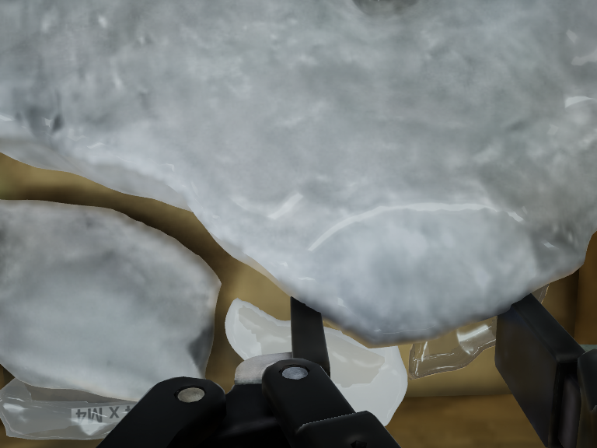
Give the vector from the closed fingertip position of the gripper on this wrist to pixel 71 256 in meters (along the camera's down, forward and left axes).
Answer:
(-0.015, 0.060, 0.107)

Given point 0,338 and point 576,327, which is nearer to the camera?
point 0,338

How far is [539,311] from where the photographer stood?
6.00 inches

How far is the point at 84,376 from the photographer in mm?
238

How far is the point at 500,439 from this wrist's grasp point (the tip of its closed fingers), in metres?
0.090

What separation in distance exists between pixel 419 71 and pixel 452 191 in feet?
0.112

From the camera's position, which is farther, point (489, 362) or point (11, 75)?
point (489, 362)

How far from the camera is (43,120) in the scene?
0.161 meters

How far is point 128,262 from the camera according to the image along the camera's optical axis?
23.3 centimetres

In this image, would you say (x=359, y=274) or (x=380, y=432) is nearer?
(x=380, y=432)

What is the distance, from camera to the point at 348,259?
150 mm

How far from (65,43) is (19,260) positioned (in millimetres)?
96

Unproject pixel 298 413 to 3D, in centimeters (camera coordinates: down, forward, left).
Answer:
(3.1, 10.8, 0.0)

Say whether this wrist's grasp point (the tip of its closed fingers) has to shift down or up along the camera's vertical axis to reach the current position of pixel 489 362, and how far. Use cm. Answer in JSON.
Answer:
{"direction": "down", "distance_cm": 3.1}

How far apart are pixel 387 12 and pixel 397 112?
0.035m

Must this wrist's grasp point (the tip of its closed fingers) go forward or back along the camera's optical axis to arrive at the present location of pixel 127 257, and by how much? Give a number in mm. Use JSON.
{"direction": "forward", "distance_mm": 61}

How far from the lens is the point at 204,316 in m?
0.240

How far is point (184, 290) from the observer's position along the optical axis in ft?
0.772

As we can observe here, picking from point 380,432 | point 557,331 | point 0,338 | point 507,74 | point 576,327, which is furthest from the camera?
point 576,327

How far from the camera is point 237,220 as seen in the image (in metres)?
0.150

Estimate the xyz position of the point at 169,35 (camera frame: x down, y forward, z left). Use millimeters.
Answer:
(-47, 164, 32)

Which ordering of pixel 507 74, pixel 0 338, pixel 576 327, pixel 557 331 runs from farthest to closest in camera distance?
pixel 576 327
pixel 0 338
pixel 507 74
pixel 557 331

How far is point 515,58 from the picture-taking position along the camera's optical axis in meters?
0.167

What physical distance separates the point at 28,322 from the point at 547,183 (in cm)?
17.6

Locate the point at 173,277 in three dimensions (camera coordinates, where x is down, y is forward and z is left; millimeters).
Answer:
(19, 234, 44)

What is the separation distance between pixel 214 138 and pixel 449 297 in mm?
66

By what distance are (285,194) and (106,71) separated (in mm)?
54
